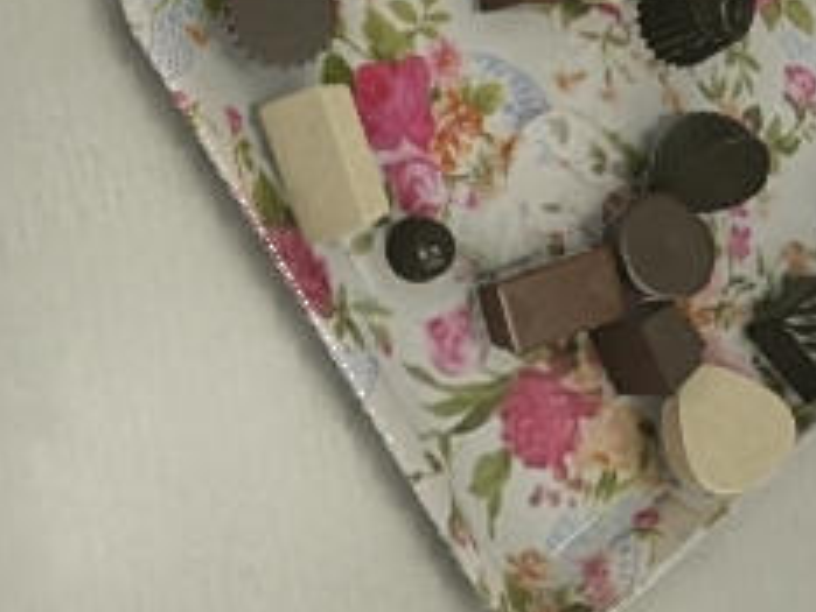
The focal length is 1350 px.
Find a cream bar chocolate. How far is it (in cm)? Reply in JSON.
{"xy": [344, 204], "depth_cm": 31.3}
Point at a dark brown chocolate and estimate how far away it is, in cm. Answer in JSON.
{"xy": [635, 347], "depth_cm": 34.3}
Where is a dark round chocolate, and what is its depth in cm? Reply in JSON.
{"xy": [292, 15], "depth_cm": 31.7}
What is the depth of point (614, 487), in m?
0.358
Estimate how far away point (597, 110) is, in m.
0.362
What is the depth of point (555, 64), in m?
0.358
